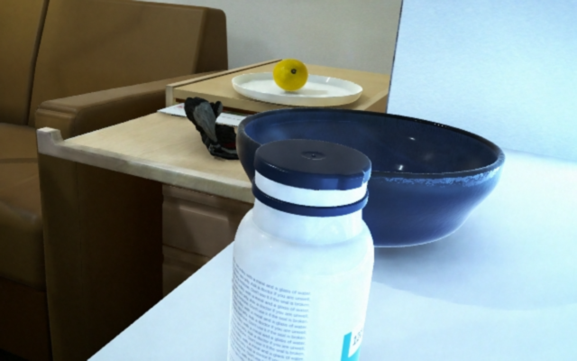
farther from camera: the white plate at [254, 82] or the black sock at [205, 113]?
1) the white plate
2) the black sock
1
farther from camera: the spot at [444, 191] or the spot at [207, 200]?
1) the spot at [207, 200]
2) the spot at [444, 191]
1
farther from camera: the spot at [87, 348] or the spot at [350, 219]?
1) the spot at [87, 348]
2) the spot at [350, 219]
1
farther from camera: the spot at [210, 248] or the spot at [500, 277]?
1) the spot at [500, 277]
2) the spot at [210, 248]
2
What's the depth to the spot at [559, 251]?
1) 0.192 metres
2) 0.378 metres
2
